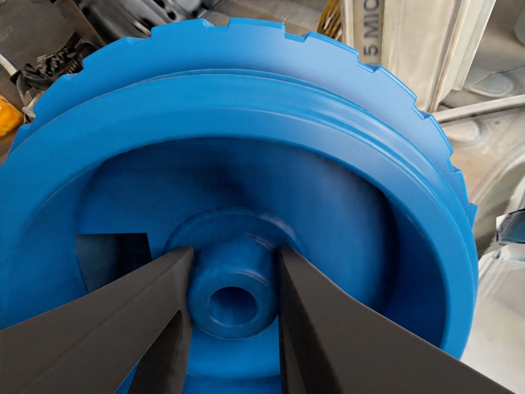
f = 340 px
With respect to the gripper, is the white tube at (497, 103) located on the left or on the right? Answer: Right.
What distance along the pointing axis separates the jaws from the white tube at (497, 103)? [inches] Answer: 6.8in.
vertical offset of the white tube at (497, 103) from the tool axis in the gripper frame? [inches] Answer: Up by 0.4in.
